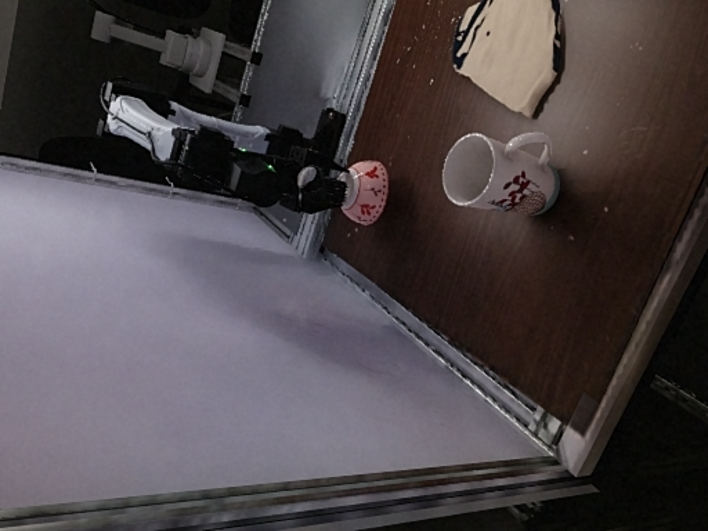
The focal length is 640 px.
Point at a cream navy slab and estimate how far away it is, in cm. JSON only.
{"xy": [513, 33], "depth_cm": 93.3}
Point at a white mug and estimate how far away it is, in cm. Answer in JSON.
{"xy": [537, 184], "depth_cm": 81.8}
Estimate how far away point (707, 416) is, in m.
1.234
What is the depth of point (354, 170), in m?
1.091
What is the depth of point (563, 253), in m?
0.837
